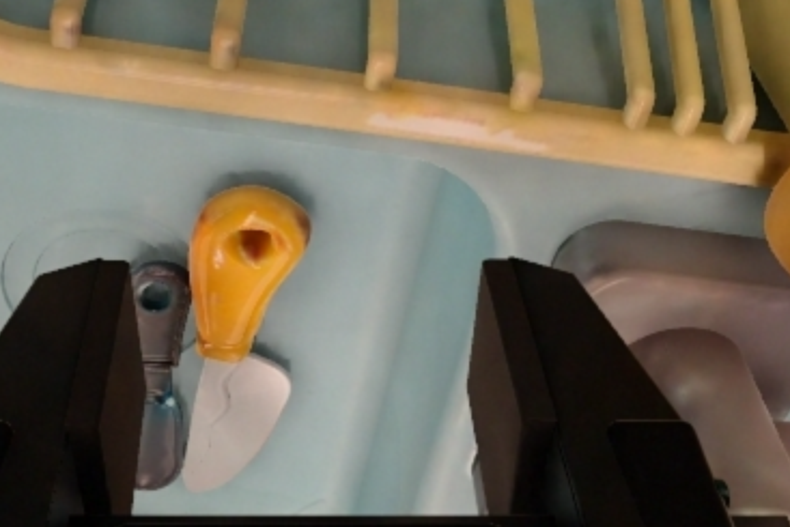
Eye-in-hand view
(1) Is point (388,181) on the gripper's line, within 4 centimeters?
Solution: no
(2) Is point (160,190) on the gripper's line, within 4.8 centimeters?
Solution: no
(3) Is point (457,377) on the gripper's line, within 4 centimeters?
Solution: no
